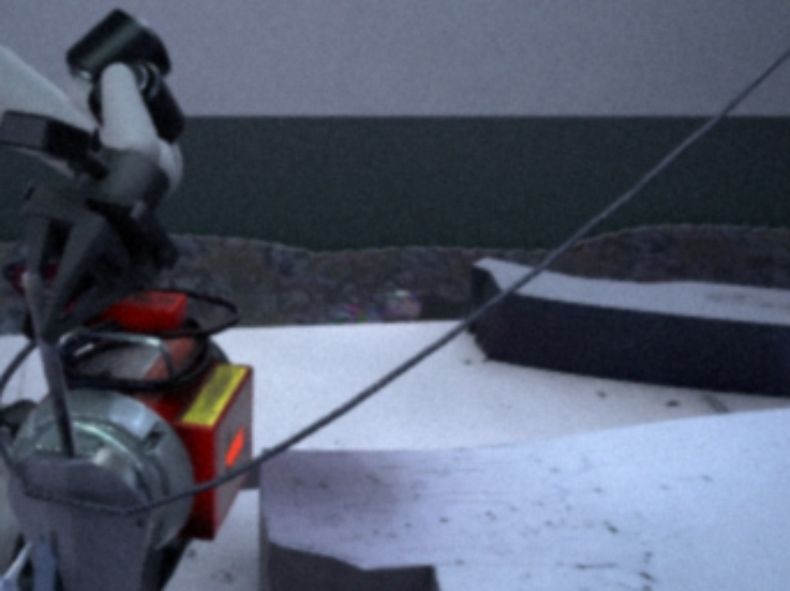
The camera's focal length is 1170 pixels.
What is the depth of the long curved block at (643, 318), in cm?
225.7
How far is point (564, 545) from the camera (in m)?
1.38
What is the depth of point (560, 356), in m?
2.15
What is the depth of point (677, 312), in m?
2.08
